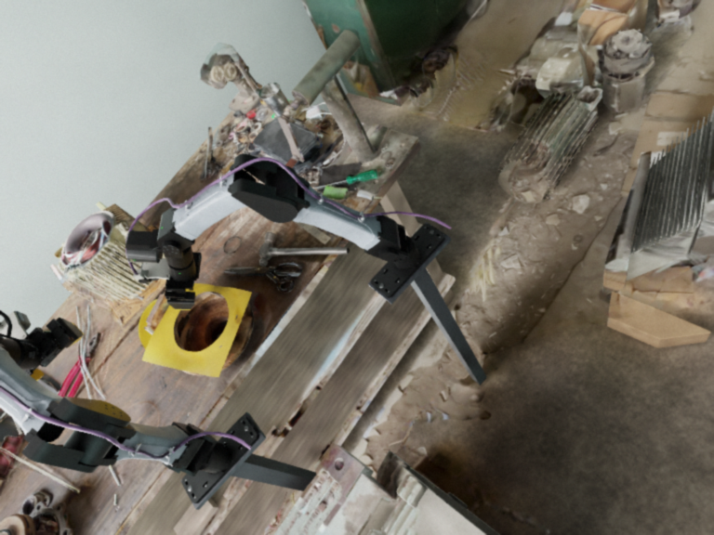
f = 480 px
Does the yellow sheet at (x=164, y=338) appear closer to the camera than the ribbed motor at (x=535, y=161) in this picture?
Yes.

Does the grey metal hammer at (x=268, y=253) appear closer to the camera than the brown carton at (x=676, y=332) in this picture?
Yes.

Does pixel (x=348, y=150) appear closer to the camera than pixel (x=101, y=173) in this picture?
Yes.

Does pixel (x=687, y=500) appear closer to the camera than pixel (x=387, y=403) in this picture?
Yes.

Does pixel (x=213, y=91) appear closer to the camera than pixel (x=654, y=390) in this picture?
No.

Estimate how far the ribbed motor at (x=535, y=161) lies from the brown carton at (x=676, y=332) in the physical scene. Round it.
0.9 m.

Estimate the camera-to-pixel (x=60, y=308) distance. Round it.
1.6 m.

